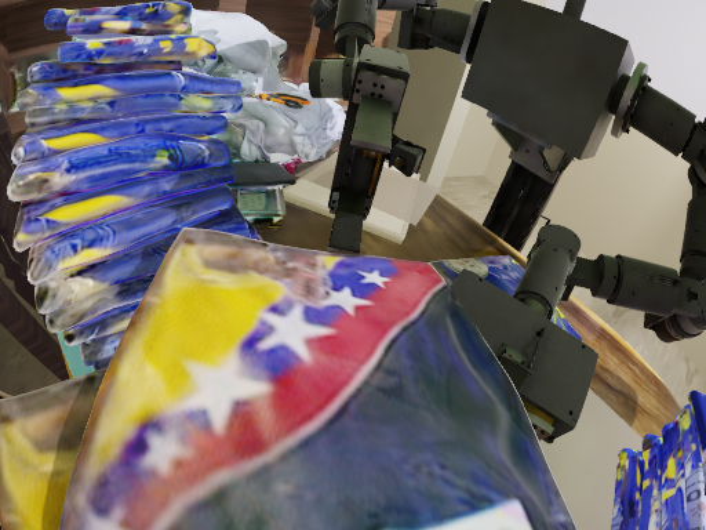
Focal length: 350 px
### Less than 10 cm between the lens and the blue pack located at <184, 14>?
no

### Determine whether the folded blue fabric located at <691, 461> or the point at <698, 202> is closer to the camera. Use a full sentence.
For the folded blue fabric located at <691, 461> versus the point at <698, 202>, closer to the camera is the folded blue fabric located at <691, 461>.

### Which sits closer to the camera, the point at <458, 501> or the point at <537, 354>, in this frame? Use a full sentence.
In the comparison between the point at <458, 501> and the point at <537, 354>, the closer to the camera is the point at <458, 501>.

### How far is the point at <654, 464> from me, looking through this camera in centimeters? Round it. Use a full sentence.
Along the camera's viewing axis, the point at <654, 464> is 23 cm out.

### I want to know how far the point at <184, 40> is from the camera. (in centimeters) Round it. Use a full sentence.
The estimated depth of the point at <184, 40> from the camera is 23 cm.

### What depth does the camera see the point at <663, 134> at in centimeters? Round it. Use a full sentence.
Judging by eye, the point at <663, 134> is 41 cm from the camera.

